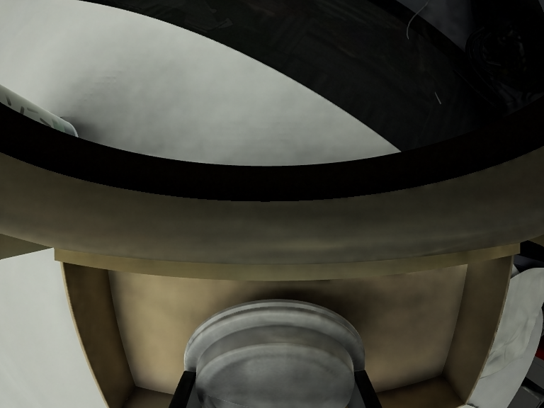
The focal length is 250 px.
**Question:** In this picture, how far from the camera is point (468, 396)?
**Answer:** 9.6 centimetres.

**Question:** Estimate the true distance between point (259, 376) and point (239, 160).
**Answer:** 10.6 centimetres.

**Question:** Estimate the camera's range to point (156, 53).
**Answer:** 12.9 centimetres.

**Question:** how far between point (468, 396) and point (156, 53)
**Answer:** 32.0 centimetres.

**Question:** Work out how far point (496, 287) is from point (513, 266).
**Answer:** 8.4 centimetres.

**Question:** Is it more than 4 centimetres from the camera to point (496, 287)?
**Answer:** Yep.

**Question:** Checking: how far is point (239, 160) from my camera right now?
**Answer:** 13.2 centimetres.

